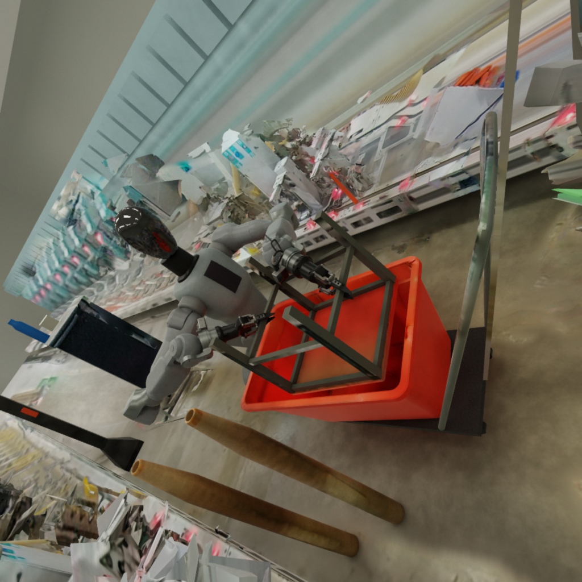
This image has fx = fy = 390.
1. Between pixel (x=339, y=404) and pixel (x=140, y=390), which is at greater depth?
1. pixel (x=339, y=404)
2. pixel (x=140, y=390)
2
2. how far away is pixel (x=332, y=255) from the camera in this shot
1. 0.62 metres
2. 1.17 metres
2
3. please estimate depth for the stool seen at (x=348, y=336)
1. 2.03 metres
2. 1.22 metres
3. 3.39 metres
4. 5.64 metres
2
4. Which of pixel (x=184, y=295) and pixel (x=360, y=335) is at the front, depth-wise?
1. pixel (x=360, y=335)
2. pixel (x=184, y=295)
1
5. How far into the scene is the dark platform trolley seen at (x=457, y=400), counting from the camera?
1. 1.22 metres
2. 2.60 metres
3. 5.55 metres
1
